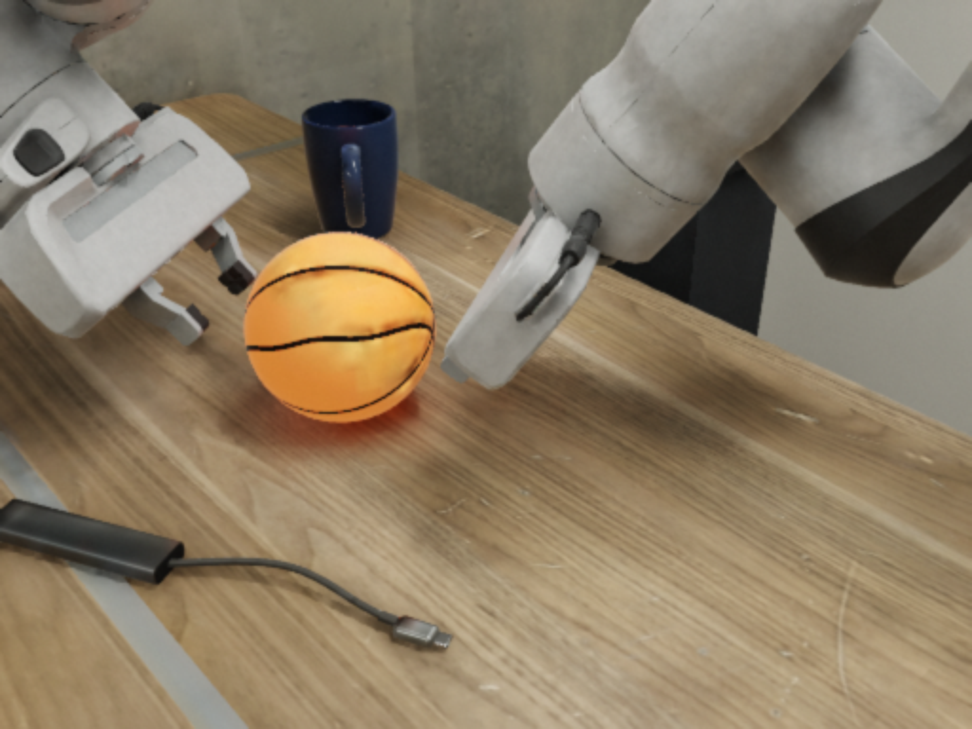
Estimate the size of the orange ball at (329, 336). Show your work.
Actual span ~ 11.6 cm
Edges: (272, 394), (407, 260)
Apparent span = sqrt((407 - 272)**2 + (394 - 260)**2) = 190 px
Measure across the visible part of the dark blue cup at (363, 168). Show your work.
Actual span ~ 7.6 cm
Edges: (307, 168), (398, 168)
Apparent span = 398 - 307 = 91 px
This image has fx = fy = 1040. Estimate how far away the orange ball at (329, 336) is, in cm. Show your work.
Distance from the camera = focal length * actual span / apparent span = 1040 * 11.6 / 190 = 63.5 cm
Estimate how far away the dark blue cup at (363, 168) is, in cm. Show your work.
Distance from the camera = focal length * actual span / apparent span = 1040 * 7.6 / 91 = 86.9 cm
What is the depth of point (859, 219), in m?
0.512
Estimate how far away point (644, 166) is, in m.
0.502
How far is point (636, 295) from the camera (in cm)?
82.2
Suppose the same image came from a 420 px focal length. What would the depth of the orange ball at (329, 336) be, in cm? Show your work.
Distance from the camera = focal length * actual span / apparent span = 420 * 11.6 / 190 = 25.6 cm
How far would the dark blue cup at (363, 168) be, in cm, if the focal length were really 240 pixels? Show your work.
Distance from the camera = focal length * actual span / apparent span = 240 * 7.6 / 91 = 20.0 cm
